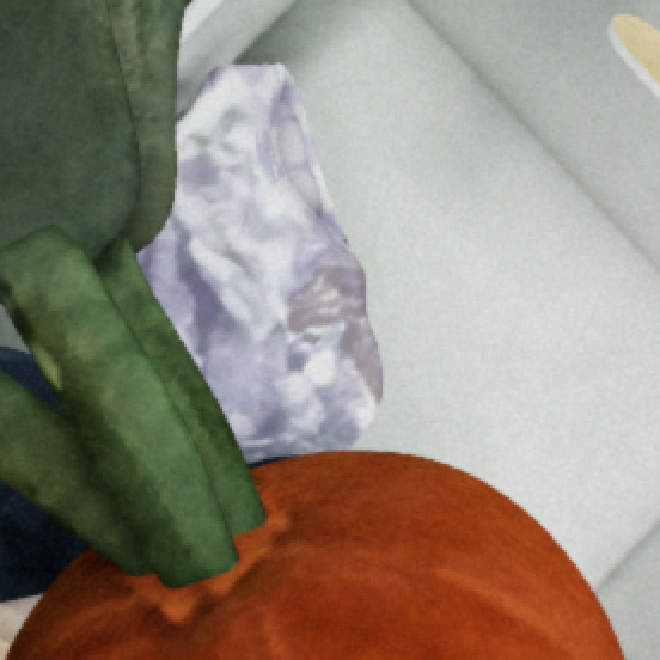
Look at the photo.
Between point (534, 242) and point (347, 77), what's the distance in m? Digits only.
0.11
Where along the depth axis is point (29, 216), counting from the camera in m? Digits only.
0.15
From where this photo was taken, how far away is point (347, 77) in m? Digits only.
0.56
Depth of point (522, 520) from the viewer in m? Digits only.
0.16
